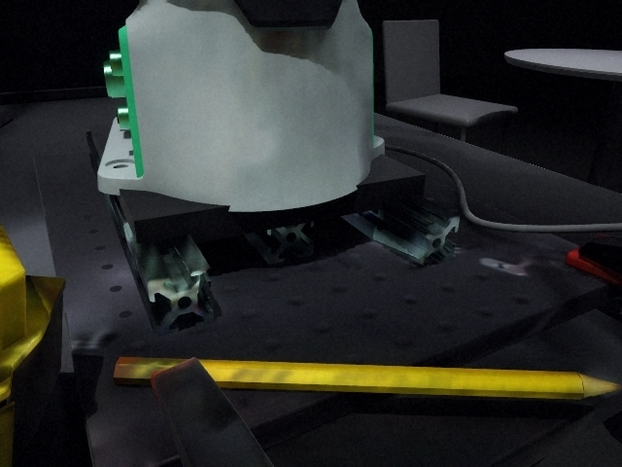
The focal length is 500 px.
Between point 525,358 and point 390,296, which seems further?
point 390,296

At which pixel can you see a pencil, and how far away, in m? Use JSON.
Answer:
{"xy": [505, 381], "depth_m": 0.190}

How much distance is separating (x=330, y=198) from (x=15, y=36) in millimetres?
620

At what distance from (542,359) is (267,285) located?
137 millimetres

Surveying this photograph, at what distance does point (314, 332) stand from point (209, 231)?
0.244 feet

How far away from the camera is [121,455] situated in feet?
0.533

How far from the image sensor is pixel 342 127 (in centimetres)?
26.8

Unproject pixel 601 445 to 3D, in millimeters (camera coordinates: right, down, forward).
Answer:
(654, 477, 1123)

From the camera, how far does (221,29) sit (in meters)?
0.229

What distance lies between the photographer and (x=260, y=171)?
0.248 m

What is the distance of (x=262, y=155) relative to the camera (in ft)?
0.809

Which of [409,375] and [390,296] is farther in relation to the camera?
[390,296]

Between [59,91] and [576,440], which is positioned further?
[576,440]

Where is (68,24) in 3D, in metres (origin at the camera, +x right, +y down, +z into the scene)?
(-0.335, -0.288, 0.693)

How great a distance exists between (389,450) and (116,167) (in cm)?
21.5

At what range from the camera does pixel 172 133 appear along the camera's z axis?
250mm

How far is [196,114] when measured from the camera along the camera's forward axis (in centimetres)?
24.4

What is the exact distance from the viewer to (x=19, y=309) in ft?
0.472
